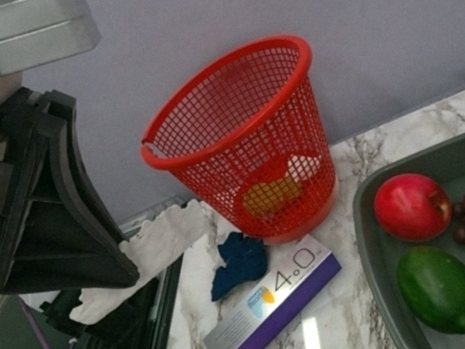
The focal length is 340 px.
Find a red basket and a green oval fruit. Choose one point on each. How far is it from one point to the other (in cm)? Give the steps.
Red basket: at (283, 231), depth ≈ 51.9 cm
Green oval fruit: at (450, 299), depth ≈ 28.8 cm
Gap in the image plane ≈ 11.5 cm
Depth gap = 51.9 - 28.8 = 23.1 cm
Total distance = √(gap in the image plane² + depth gap²) = √(11.5² + 23.1²) = 25.8 cm
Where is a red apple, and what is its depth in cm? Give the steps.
Location: (409, 194)
Edge pixels: (412, 173), (412, 241)
Span in the image = 241 - 173 = 68 px
Actual span ≈ 7.4 cm
Depth = focal length · actual span / span in the image = 340 · 7.4 / 68 = 37.0 cm
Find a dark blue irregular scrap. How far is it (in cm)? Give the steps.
Location: (244, 257)
Edge pixels: (220, 266), (266, 272)
Span in the image = √((266 - 220)² + (272 - 266)²) = 46 px
Actual span ≈ 6.9 cm
Depth = focal length · actual span / span in the image = 340 · 6.9 / 46 = 51.0 cm
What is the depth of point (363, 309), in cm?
38.2
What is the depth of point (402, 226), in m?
0.360
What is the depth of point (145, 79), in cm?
57.9
